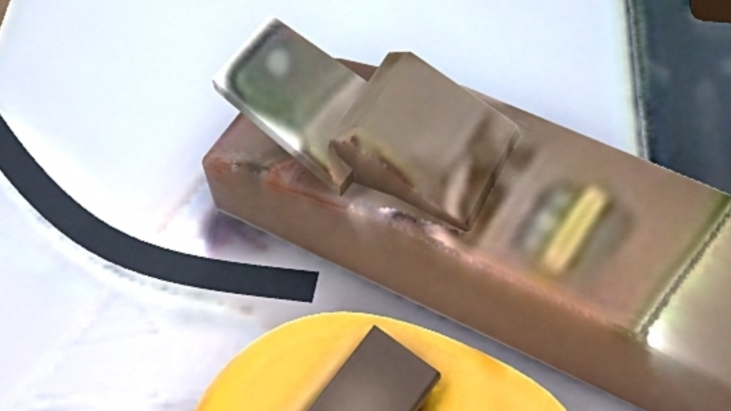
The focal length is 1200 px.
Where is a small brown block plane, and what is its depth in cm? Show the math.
Location: (627, 273)
Edge pixels: (467, 327), (562, 126)
Size in the image = √((562 - 467)² + (327 - 126)²) = 222 px
Physical size ≈ 4.6 cm
Distance from the camera = focal length × physical size / size in the image = 1200 × 4.6 / 222 = 24.9 cm
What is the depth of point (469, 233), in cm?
23.4
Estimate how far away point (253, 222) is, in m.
0.269
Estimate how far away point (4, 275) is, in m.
0.270
